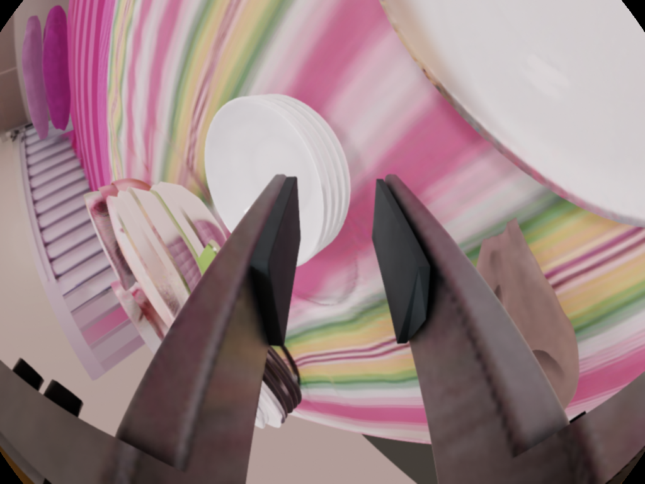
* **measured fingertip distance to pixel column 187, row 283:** 5.1 inches
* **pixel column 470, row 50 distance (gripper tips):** 2.7 inches
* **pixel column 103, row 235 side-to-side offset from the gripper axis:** left: 9.1 inches
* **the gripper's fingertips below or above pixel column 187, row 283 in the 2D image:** above
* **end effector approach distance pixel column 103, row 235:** 4.0 inches
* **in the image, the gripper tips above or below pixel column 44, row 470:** above
